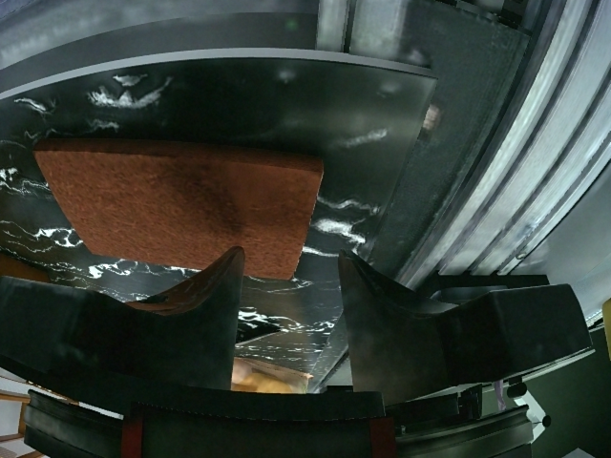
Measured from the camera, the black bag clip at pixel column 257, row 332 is 31.8 centimeters away.
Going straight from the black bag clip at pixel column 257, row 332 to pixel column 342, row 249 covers 21.7 centimeters.
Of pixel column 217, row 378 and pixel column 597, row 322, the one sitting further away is pixel column 597, row 322.
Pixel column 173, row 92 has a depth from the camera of 10.0 centimeters.
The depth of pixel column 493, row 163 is 12.2 centimeters.
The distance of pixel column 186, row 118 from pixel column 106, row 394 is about 11.0 centimeters.
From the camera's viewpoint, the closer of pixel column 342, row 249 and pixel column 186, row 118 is pixel column 186, row 118.
